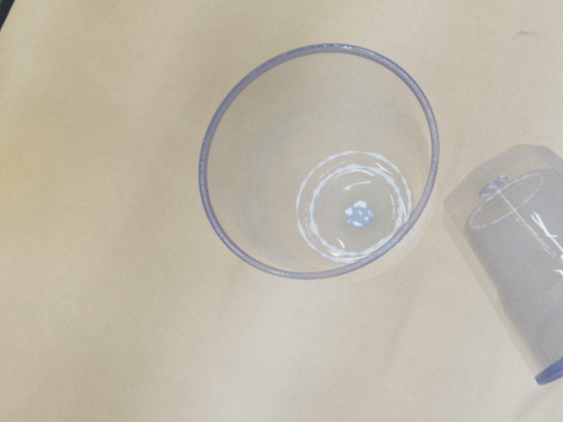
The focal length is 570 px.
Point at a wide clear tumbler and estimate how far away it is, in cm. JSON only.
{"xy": [331, 152], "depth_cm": 26.4}
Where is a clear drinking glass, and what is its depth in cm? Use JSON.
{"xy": [534, 249], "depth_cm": 19.0}
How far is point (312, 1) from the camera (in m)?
0.311
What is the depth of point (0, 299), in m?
0.345
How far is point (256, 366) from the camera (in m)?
0.273
